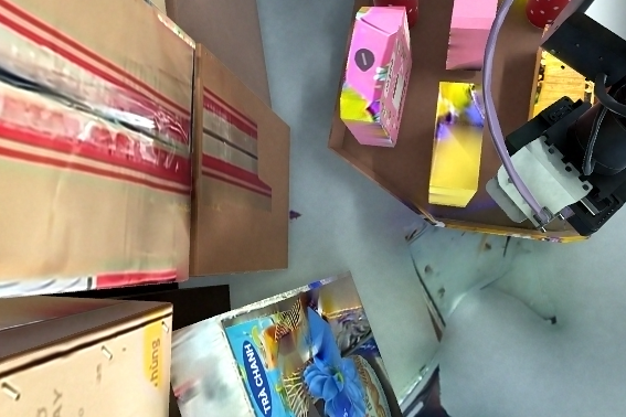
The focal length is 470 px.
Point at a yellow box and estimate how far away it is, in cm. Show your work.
Pixel: (458, 135)
Edge pixels: (434, 141), (481, 146)
Size in the image = √((481 − 434)² + (146 − 141)²) = 47 px
Actual size ≈ 4.6 cm
Distance = focal length × actual size / size in the image = 470 × 4.6 / 47 = 46.0 cm
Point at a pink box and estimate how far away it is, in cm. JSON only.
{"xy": [377, 43], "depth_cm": 50.8}
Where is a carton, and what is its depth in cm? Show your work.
Pixel: (225, 212)
Edge pixels: (238, 273), (243, 82)
Size in the image = √((243 − 238)² + (273 − 82)²) = 191 px
Actual size ≈ 22.1 cm
Distance = focal length × actual size / size in the image = 470 × 22.1 / 191 = 54.4 cm
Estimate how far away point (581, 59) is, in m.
0.34
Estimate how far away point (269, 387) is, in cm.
43.7
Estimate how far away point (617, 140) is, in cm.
36.8
